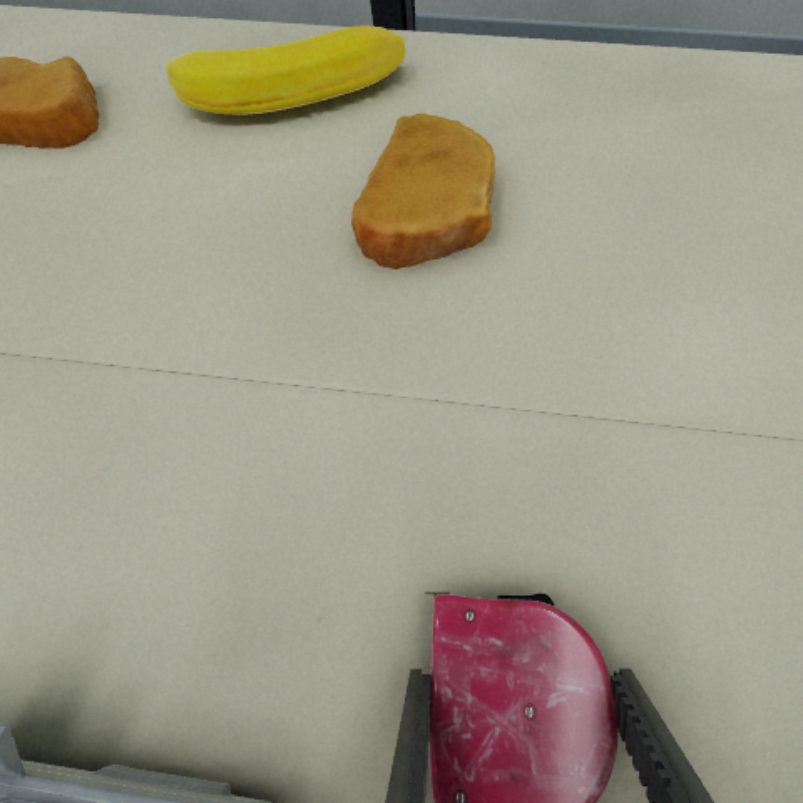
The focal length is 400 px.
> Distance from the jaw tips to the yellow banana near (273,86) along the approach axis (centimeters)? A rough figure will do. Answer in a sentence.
Along the tool axis, the yellow banana near (273,86) sits beyond the tool tip by 19 centimeters.
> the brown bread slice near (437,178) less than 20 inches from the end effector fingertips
yes
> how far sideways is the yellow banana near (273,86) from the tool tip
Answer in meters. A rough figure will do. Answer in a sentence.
Measured left/right from the fingertips, the yellow banana near (273,86) sits 0.15 meters to the left.
